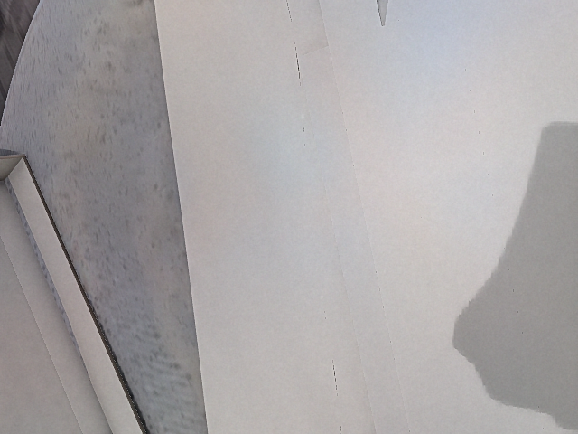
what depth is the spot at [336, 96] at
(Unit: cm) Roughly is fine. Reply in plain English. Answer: Relative to the camera, the spot at [336, 96] sits at a depth of 31 cm.
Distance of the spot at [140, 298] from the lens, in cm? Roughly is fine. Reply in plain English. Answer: From the lens, the spot at [140, 298] is about 38 cm away.
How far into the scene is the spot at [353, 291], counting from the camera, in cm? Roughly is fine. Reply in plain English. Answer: Seen from the camera, the spot at [353, 291] lies at a depth of 31 cm.
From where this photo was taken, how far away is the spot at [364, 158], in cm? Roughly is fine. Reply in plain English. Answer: The spot at [364, 158] has a depth from the camera of 30 cm.
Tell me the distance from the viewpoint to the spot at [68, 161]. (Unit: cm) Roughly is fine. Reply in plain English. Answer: The spot at [68, 161] appears at a camera distance of 40 cm.
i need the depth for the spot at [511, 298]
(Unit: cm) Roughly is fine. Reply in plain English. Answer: Looking through the camera, the spot at [511, 298] is about 27 cm away.
